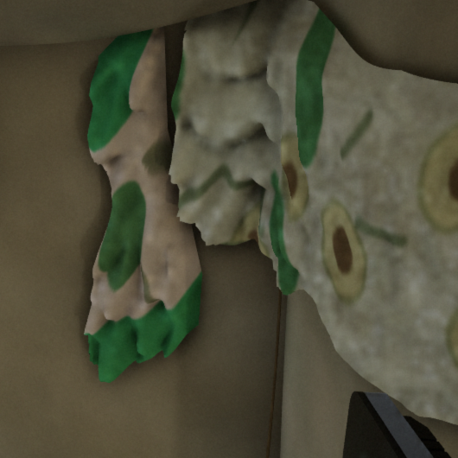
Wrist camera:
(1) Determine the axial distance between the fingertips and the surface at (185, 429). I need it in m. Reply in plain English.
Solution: It's 0.256 metres.
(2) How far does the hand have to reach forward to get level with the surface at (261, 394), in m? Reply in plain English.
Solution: Roughly 0.242 metres.
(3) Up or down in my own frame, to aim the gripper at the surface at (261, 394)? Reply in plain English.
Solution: Move the gripper down.
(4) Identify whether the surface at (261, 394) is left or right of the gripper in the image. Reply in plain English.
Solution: right
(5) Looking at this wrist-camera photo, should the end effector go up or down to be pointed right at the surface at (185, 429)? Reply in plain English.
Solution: Move the hand down.
